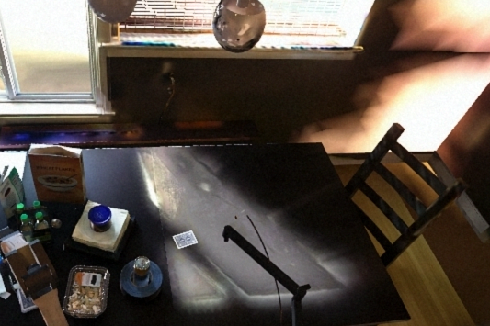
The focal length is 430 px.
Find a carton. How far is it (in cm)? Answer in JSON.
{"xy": [54, 162], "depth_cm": 160.9}
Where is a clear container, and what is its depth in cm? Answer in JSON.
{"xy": [95, 280], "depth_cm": 150.7}
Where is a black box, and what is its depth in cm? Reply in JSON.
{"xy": [107, 258], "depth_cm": 161.4}
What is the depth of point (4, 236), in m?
1.361
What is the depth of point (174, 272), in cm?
164.0
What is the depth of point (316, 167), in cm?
211.8
